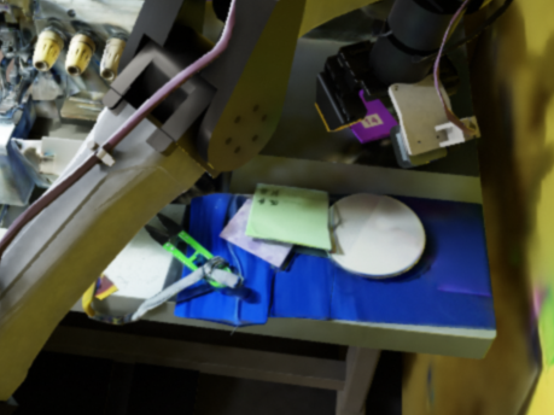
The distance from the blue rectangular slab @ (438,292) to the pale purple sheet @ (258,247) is 16.9 cm.
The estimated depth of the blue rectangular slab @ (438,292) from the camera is 67.2 cm.
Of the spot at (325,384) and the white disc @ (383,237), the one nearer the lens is the white disc @ (383,237).
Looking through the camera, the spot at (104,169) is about 43.1 cm away.
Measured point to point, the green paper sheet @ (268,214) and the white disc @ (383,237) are 11.1 cm apart.
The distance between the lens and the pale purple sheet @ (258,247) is 68.3 cm.
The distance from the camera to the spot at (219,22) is 66.2 cm.
